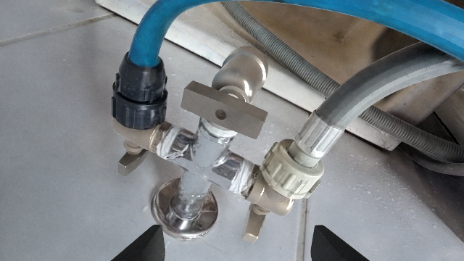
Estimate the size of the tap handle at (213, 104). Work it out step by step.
Actual size ≈ 3.8 cm
Endpoints: (183, 92), (263, 126)
Size in the image = √((263 - 183)² + (126 - 92)²) = 87 px
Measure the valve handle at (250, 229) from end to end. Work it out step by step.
Actual size ≈ 2.0 cm
Endpoints: (247, 242), (256, 213)
Size in the image = √((256 - 247)² + (242 - 213)²) = 30 px
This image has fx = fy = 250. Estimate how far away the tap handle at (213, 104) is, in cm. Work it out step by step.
Distance from the camera = focal length · actual size / size in the image = 250 · 3.8 / 87 = 10.9 cm
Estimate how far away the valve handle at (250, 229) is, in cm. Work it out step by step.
Distance from the camera = focal length · actual size / size in the image = 250 · 2.0 / 30 = 16.7 cm
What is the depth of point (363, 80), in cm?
11.8
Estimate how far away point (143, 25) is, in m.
0.118
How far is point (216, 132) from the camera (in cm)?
13.6
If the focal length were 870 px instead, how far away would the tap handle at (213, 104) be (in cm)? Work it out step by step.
Distance from the camera = focal length · actual size / size in the image = 870 · 3.8 / 87 = 38.0 cm
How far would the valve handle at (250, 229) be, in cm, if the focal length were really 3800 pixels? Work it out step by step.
Distance from the camera = focal length · actual size / size in the image = 3800 · 2.0 / 30 = 253.3 cm
